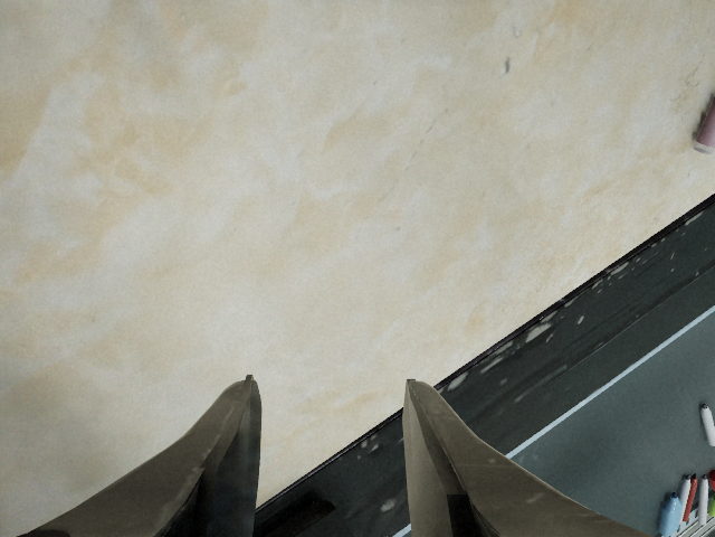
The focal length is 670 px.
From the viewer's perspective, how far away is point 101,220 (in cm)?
23.5

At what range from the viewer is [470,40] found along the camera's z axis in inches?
10.75

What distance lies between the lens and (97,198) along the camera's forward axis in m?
0.230

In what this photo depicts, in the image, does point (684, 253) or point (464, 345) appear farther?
point (684, 253)

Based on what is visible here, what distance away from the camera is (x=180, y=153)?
23.7 cm

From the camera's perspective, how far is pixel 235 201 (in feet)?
0.845

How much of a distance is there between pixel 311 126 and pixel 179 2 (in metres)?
0.067

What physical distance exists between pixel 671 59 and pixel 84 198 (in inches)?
11.30

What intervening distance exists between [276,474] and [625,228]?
24.4cm

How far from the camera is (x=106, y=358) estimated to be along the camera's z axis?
0.266m

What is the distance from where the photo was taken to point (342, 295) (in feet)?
1.024

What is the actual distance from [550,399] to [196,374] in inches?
10.58

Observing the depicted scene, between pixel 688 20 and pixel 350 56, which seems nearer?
pixel 350 56

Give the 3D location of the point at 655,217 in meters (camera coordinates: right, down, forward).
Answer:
(0.180, -0.031, 0.408)

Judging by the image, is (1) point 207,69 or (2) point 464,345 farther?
(2) point 464,345

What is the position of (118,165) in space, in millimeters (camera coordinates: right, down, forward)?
(-81, -35, 228)

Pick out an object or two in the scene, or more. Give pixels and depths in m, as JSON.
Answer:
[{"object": "blue highlighter", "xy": [670, 515], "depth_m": 0.705}, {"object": "pen", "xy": [701, 507], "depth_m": 0.757}]

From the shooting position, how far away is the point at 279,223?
0.273m
